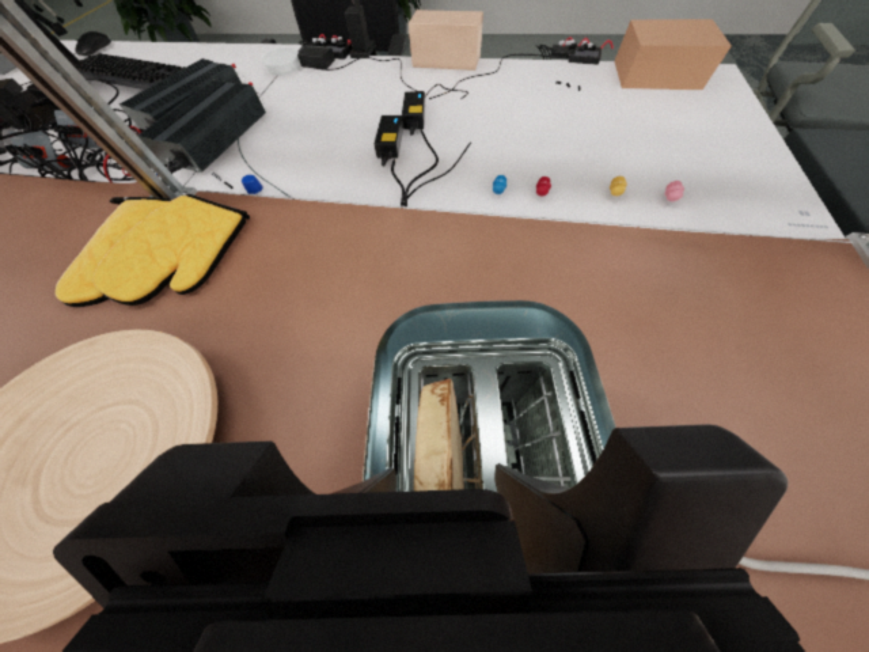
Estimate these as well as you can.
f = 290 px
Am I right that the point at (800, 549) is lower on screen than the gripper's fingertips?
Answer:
Yep.
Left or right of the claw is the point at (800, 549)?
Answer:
Pretty sure it's right.
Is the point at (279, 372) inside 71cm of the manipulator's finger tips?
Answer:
Yep
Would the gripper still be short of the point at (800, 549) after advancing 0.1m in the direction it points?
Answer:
Nope
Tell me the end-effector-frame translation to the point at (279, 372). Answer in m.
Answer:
The gripper should go 0.215m to the left, 0.085m down and 0.224m forward.
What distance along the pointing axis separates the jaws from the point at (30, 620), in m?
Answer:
0.018m forward.
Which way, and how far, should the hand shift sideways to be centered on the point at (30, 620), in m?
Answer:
Maybe 0.354m to the left.
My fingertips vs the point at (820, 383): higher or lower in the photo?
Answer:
In the photo, the fingertips appear lower than the point at (820, 383).
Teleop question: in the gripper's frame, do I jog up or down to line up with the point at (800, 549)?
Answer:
The gripper should go down.
